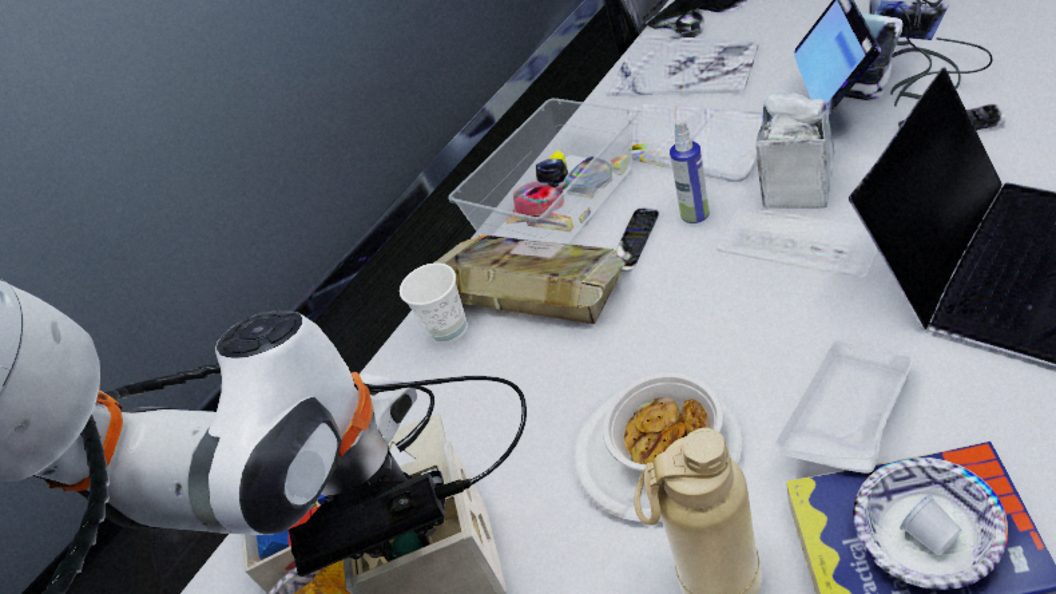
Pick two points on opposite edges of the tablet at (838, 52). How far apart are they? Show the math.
Physical span ≈ 18.1 cm
Edge pixels: (806, 34), (887, 79)
Apparent span = √((887 − 806)² + (79 − 34)²) = 93 px
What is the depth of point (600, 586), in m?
0.964
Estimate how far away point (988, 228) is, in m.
1.262
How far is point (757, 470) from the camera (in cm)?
104.0
